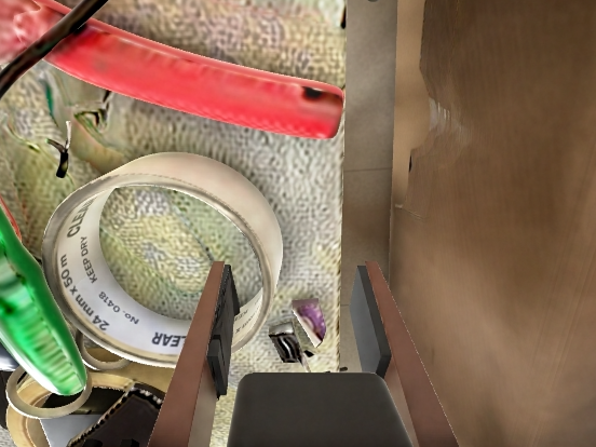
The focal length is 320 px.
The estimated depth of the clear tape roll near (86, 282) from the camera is 138 mm.
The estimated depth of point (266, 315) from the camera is 132 mm.
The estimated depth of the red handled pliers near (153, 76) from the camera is 92 mm.
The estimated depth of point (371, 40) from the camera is 828 mm.
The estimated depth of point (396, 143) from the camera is 855 mm.
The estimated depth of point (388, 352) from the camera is 94 mm.
